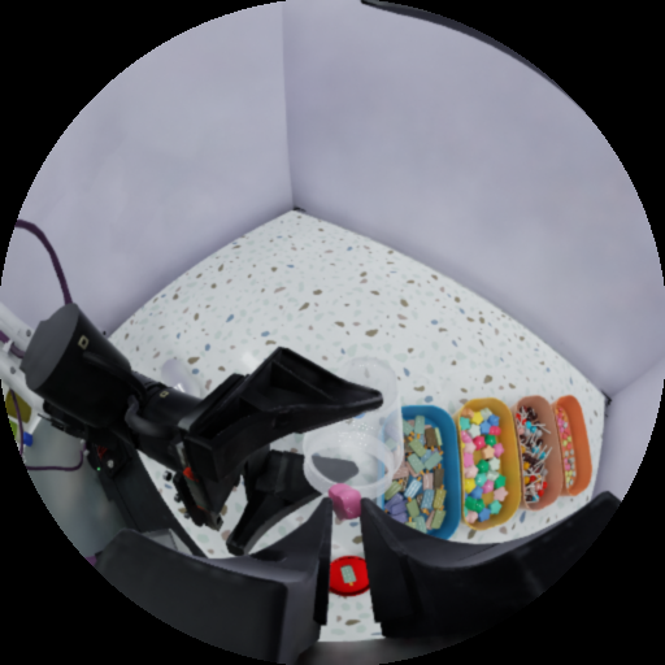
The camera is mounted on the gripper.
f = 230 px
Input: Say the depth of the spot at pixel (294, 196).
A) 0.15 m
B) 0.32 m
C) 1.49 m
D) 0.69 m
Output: D)
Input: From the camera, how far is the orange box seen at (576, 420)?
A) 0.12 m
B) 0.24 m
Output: B)
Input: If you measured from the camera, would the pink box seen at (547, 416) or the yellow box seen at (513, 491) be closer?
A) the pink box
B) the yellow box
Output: B)
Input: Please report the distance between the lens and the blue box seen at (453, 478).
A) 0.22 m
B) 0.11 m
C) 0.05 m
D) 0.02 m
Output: A)
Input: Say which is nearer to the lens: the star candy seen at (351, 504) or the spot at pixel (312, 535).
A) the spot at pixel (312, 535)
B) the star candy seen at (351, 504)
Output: A)
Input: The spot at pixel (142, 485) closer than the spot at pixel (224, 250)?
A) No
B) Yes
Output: B)
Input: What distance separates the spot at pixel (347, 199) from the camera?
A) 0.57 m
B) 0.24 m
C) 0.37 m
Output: A)
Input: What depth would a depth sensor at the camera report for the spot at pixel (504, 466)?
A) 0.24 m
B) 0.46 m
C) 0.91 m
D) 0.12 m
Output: A)
